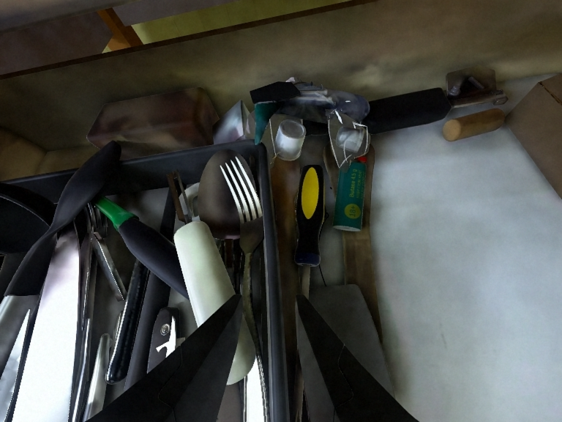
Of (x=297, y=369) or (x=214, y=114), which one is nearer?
(x=297, y=369)

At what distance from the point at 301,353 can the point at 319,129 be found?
0.207 meters

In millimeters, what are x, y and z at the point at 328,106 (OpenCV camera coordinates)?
(50, -109, 193)

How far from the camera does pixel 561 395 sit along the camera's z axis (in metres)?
0.118

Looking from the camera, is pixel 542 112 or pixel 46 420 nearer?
pixel 46 420

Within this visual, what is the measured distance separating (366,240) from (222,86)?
23.0cm

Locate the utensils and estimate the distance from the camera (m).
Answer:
[55,352], 0.143 m

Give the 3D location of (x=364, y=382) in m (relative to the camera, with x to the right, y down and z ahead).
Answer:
(0.021, 0.043, 0.047)

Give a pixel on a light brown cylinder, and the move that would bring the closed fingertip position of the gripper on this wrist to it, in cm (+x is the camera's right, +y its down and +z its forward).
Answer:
(480,119), offset (20.2, -13.6, 8.8)

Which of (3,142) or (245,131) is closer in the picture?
(245,131)

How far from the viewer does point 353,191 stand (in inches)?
6.73

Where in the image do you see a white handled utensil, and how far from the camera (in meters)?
(205, 261), 0.132 meters

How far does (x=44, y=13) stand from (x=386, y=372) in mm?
208

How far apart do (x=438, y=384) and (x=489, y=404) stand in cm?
2.9

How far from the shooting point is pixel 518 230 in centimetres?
15.9

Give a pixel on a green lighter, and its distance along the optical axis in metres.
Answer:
(353,187), 0.173 metres

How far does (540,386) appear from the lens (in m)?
0.121

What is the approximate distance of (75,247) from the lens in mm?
176

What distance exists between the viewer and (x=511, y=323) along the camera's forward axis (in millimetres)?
135

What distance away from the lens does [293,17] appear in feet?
0.543

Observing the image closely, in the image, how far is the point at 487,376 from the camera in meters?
0.126

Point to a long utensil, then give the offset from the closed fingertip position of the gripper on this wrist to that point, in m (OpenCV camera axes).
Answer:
(43, 250), offset (-0.204, -0.012, 0.070)
